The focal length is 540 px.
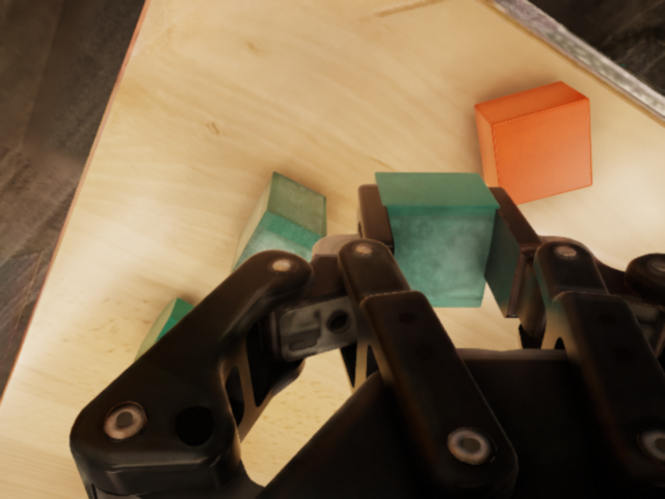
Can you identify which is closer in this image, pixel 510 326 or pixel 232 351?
pixel 232 351

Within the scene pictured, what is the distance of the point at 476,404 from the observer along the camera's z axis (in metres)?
0.075

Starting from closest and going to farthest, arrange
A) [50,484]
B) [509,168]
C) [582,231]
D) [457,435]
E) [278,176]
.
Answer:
[457,435]
[509,168]
[278,176]
[582,231]
[50,484]

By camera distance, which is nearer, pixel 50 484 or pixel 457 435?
pixel 457 435

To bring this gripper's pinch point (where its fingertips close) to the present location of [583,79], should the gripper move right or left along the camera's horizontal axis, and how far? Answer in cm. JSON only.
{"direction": "right", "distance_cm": 7.4}

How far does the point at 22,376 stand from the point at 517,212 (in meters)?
0.279

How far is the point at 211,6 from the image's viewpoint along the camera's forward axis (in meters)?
0.205

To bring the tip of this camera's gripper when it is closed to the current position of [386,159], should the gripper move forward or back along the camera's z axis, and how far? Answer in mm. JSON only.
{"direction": "forward", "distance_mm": 71}

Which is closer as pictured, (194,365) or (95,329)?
(194,365)

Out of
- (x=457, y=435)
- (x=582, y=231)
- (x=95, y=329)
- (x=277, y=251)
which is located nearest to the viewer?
(x=457, y=435)

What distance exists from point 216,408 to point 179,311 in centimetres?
18.3

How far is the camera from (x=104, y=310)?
0.905 ft

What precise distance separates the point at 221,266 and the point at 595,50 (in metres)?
0.217

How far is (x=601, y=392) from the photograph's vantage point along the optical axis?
0.077m

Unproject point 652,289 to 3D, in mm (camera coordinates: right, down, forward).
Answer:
(66, 8, 112)

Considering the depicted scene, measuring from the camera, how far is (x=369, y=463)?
0.244 feet

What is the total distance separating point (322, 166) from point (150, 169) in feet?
0.247

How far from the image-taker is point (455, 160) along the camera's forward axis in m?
0.239

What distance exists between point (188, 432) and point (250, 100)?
0.174m

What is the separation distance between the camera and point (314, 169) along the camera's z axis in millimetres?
240

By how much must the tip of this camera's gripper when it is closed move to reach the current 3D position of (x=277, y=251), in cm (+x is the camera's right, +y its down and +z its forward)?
(-4.0, 1.1, -4.8)

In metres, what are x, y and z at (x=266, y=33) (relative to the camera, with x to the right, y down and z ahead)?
(-0.026, -0.083, 0.211)

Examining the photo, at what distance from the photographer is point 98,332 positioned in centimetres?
28.3

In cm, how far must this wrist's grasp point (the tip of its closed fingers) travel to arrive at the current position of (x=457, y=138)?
8.1

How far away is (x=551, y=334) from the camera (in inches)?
4.04

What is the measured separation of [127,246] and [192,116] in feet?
0.240

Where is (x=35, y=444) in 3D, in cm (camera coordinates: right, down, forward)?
(-17.7, 11.6, 32.5)
